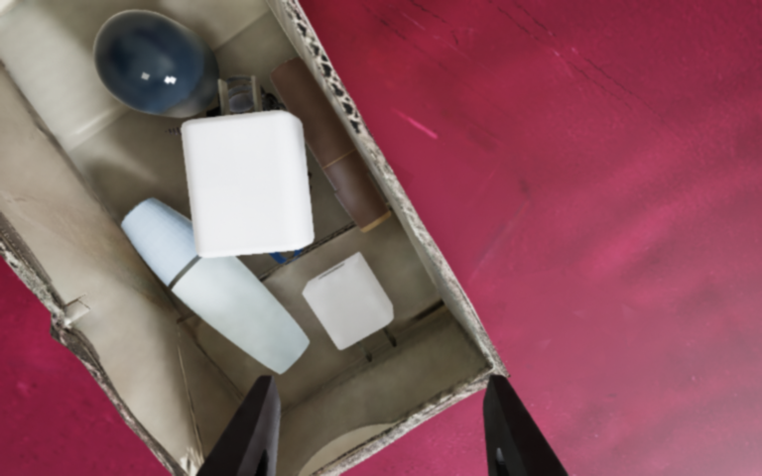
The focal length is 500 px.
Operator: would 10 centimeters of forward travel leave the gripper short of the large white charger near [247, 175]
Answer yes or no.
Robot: No.
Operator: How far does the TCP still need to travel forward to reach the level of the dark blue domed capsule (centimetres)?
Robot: 10.0 centimeters.
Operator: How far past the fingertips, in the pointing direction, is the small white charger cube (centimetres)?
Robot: 6.9 centimeters.
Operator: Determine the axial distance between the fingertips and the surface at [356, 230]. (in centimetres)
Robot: 9.8 centimeters.
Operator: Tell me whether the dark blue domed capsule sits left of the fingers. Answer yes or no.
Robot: Yes.
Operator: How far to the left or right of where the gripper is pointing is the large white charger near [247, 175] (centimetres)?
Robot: 4.7 centimeters to the left.
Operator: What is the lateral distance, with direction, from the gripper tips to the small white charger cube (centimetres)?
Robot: 1.6 centimeters to the left.
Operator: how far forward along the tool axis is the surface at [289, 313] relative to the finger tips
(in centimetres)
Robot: 7.8 centimeters.
